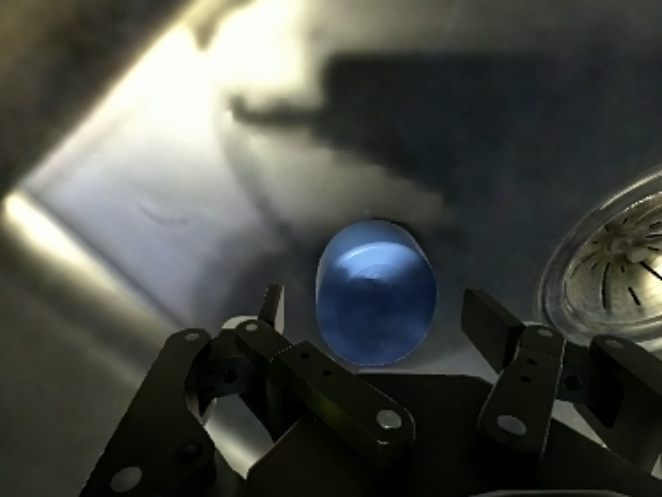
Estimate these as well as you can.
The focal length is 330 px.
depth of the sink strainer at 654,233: 20.3 centimetres
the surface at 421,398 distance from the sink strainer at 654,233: 20.8 centimetres
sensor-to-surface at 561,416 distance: 24.5 centimetres
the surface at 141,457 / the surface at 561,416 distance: 28.3 centimetres
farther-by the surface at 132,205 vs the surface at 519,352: 5.3 centimetres
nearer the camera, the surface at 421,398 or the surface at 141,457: The surface at 141,457
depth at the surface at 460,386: 9.1 centimetres
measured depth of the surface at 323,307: 14.7 centimetres
